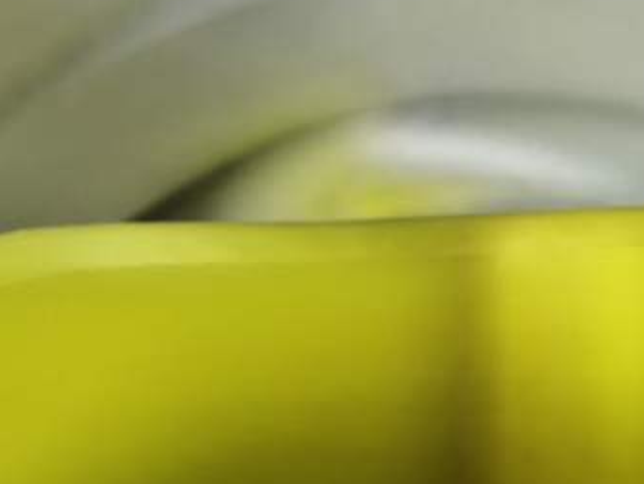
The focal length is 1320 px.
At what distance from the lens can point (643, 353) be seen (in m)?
0.065

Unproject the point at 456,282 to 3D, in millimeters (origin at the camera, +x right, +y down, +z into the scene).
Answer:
(7, 2, 66)

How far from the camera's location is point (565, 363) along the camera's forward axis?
0.214 ft

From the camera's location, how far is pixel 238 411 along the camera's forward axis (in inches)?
2.62

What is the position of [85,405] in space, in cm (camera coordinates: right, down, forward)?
(-1.2, 0.8, 6.7)

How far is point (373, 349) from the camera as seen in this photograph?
66 mm

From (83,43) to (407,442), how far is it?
0.036m

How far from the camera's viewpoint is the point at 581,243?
0.215 feet

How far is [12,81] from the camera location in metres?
0.086

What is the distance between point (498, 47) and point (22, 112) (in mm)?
36

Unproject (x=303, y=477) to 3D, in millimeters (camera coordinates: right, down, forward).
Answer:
(-1, 12, 66)

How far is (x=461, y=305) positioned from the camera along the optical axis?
2.60 inches

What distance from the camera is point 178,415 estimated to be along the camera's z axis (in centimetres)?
6.7

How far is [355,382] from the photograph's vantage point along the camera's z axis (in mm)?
66

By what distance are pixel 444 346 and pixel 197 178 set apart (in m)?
0.048

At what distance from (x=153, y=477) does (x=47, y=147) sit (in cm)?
3.4
